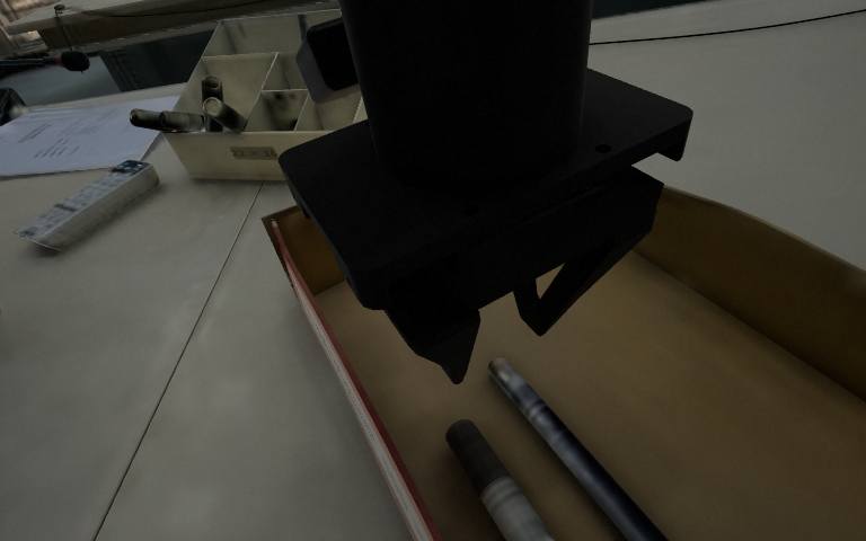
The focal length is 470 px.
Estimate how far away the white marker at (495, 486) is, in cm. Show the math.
Physical size ≈ 1.8 cm
Endpoints: (479, 498), (511, 476)
Size in the image = √((511 - 479)² + (498 - 476)²) = 39 px
Depth = focal length × physical size / size in the image = 470 × 1.8 / 39 = 21.7 cm
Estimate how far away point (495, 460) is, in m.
0.225
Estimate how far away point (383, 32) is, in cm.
9.4
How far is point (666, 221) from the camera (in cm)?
29.9
